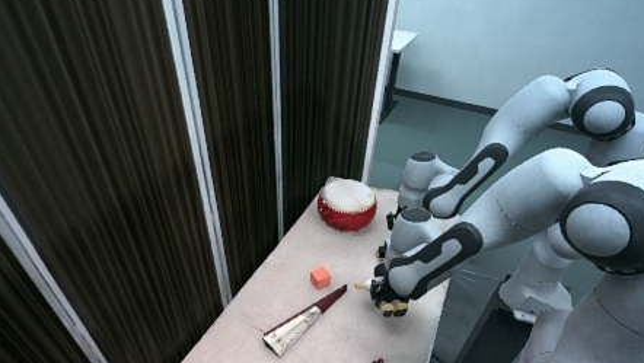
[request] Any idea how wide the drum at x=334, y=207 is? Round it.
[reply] 0.2 meters wide.
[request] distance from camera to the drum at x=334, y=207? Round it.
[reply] It's 1.3 meters away.
